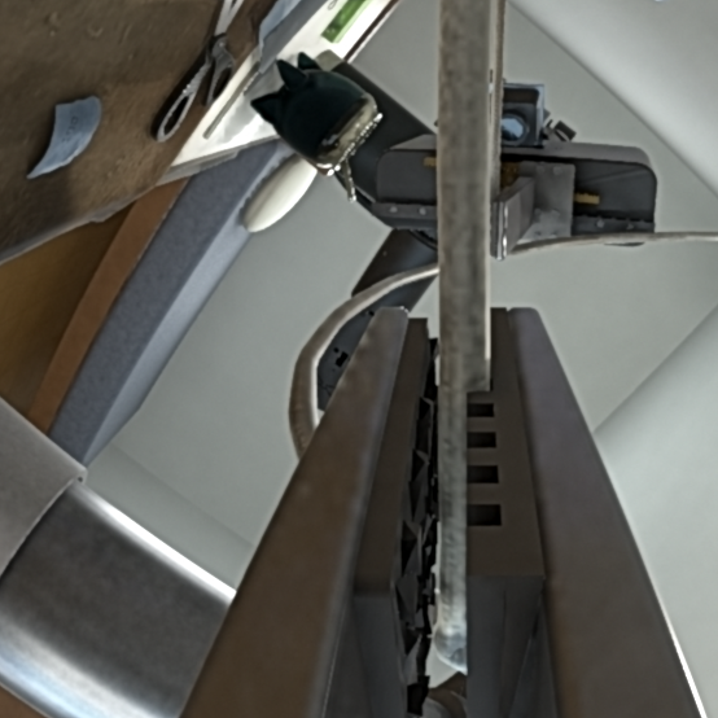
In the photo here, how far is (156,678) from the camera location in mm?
360

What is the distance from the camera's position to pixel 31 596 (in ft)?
1.14

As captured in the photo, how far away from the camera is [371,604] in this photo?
33mm

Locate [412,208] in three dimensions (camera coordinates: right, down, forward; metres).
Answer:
(0.026, -0.077, 0.327)

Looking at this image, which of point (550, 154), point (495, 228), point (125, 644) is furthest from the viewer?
point (125, 644)

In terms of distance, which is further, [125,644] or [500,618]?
[125,644]

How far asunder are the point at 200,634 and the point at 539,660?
0.41 metres

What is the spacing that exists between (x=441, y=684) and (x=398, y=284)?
0.45 m

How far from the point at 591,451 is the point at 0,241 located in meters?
0.40

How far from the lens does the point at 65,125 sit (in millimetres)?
315

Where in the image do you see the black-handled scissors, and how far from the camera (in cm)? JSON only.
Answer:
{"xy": [214, 60], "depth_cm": 44.2}

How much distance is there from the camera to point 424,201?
0.33 metres

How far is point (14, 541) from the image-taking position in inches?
13.67

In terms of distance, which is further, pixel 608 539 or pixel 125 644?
pixel 125 644

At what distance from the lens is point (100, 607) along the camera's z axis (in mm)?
363

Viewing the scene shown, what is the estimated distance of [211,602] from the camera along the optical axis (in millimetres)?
414

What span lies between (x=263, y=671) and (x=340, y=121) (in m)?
0.64

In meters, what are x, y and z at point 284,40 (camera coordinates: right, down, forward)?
(-0.077, -0.289, 0.555)
